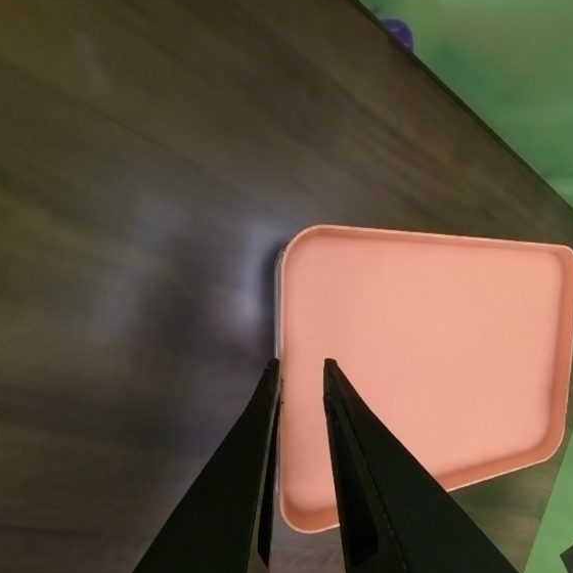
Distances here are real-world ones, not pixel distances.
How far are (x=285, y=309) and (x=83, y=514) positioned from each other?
22.0cm

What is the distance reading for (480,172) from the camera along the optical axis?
0.24 m

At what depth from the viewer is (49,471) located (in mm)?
146

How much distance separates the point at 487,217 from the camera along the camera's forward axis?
0.25 metres

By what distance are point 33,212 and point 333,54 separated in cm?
26.8

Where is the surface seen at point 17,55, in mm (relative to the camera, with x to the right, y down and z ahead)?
(-170, -145, 145)

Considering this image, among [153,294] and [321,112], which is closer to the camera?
[153,294]

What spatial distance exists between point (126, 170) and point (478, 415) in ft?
1.22

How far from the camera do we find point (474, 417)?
19.1 cm

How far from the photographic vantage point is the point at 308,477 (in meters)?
0.15

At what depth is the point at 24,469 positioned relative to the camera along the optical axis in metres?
0.14

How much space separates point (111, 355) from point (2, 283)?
0.08m

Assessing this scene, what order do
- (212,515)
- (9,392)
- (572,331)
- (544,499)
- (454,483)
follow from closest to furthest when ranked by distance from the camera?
(212,515), (9,392), (454,483), (572,331), (544,499)

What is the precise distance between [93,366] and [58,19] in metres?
0.23

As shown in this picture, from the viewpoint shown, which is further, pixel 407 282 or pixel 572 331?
pixel 572 331

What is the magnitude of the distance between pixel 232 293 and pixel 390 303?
5.13 inches

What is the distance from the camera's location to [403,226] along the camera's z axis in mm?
220

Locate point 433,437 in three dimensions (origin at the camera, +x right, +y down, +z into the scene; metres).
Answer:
(0.134, 0.138, 0.179)

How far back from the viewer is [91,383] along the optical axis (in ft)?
0.50

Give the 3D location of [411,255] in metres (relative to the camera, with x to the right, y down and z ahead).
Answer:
(0.103, -0.025, 0.171)

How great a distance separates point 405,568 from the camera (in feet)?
0.10

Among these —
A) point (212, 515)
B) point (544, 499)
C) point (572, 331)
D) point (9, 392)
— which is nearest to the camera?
point (212, 515)

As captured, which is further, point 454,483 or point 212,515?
point 454,483
